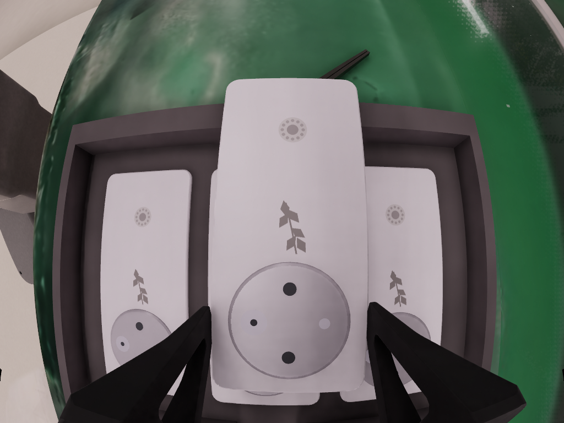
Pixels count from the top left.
Q: 0.08 m: is the white rectangular panel near (x=309, y=301) farther than that from the camera? Reply YES or NO.
A: YES
Q: Can you tell if the surface at (x=81, y=309) is more than 0.38 m away from the camera? Reply YES or NO.
A: NO
Q: Looking at this photo, would you say the surface at (x=332, y=270) is nearer to the camera than the surface at (x=19, y=95)? Reply YES or NO.
A: YES
Q: Depth of the surface at (x=5, y=147) from the viewer (metres)? Just the number.
A: 0.268
Q: What distance is the surface at (x=357, y=132) from the camera at (metres)? Just the number.
A: 0.134
Q: How far away from the viewer does the surface at (x=338, y=314) sit (metres)? Just the number.
A: 0.116
